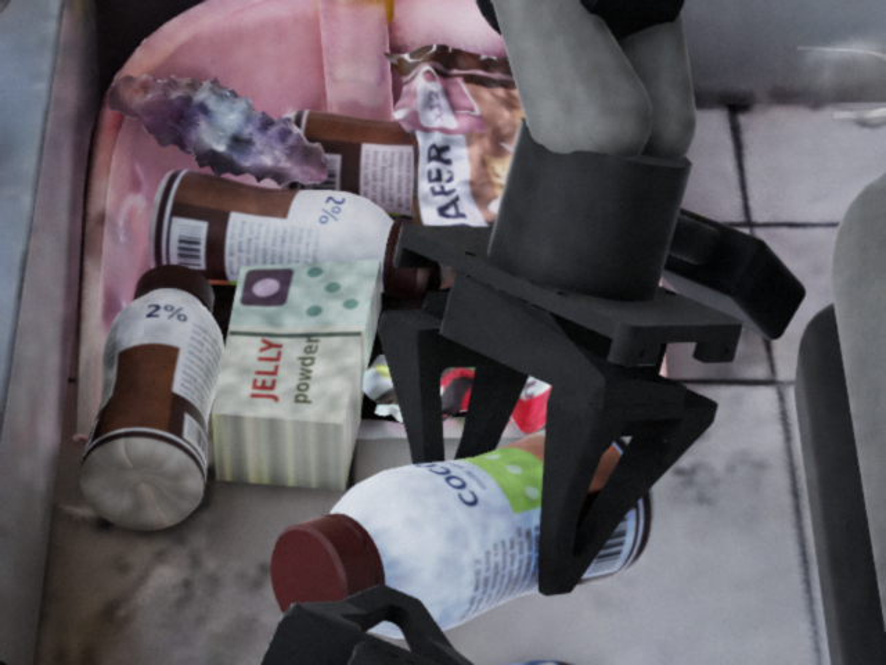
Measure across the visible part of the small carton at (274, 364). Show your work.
True size ≈ 6.5 cm
Edges: (223, 355), (362, 381)
Apparent size = √((362 - 223)² + (381 - 355)²) = 141 px
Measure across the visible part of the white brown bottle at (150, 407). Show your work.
True size ≈ 4.8 cm
Edges: (101, 401), (208, 416)
Apparent size = √((208 - 101)² + (416 - 401)²) = 108 px
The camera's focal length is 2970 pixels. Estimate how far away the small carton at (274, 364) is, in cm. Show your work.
Distance = focal length · true size / apparent size = 2970 · 6.5 / 141 = 136.9 cm
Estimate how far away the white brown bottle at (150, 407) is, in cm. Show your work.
Distance = focal length · true size / apparent size = 2970 · 4.8 / 108 = 132.0 cm
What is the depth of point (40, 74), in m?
1.32
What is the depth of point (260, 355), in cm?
134.9
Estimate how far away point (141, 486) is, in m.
1.31
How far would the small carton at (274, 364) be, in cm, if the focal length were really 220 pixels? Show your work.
Distance = focal length · true size / apparent size = 220 · 6.5 / 141 = 10.1 cm
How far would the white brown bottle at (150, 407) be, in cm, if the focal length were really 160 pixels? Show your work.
Distance = focal length · true size / apparent size = 160 · 4.8 / 108 = 7.1 cm
